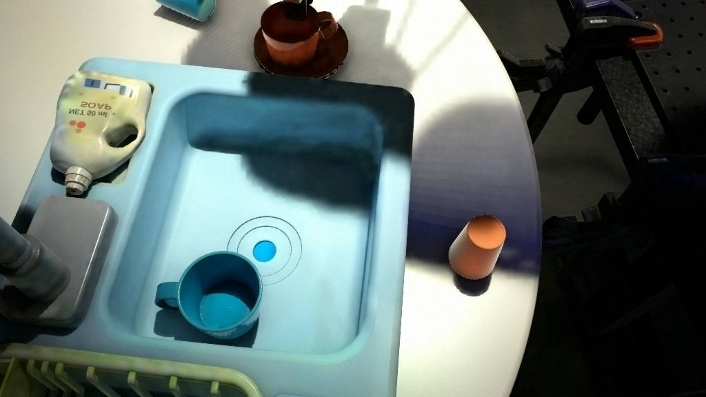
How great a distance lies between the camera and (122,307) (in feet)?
1.29

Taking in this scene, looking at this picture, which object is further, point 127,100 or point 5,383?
point 127,100

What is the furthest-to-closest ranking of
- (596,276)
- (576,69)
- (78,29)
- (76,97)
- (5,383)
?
(596,276)
(576,69)
(78,29)
(76,97)
(5,383)

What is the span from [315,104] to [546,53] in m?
1.78

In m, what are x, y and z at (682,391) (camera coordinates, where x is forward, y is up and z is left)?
(1.280, -0.428, -0.730)

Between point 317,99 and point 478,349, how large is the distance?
0.24 metres

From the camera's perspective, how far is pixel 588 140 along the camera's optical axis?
1.85m

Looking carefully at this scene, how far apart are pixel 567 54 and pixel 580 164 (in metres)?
1.19

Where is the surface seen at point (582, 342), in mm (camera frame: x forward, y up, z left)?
(1532, -383, -610)

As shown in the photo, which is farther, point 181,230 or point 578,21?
point 578,21

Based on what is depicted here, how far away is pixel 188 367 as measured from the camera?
13.38 inches

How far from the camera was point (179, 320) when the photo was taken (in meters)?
0.42

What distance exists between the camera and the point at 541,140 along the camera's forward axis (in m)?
1.84

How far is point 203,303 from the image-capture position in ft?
1.41

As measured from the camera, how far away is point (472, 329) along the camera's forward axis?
0.47 meters

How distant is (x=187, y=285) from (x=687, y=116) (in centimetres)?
54.2

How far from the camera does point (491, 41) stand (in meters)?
2.04

